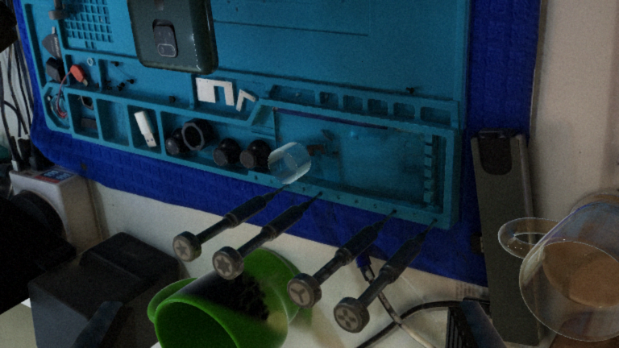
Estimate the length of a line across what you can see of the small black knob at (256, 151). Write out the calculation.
True size: about 2.1 cm
Edge pixels: (256, 139), (256, 166)
Size in pixels = 166 - 139 = 27 px
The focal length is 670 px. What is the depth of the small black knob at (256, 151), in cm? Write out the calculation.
Depth = focal length * true size / size in pixels = 670 * 2.1 / 27 = 52.1 cm
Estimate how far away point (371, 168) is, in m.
0.48
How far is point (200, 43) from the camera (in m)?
0.40
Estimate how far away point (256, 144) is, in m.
0.52
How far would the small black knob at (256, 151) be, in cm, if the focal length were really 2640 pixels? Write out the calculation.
Depth = focal length * true size / size in pixels = 2640 * 2.1 / 27 = 205.3 cm
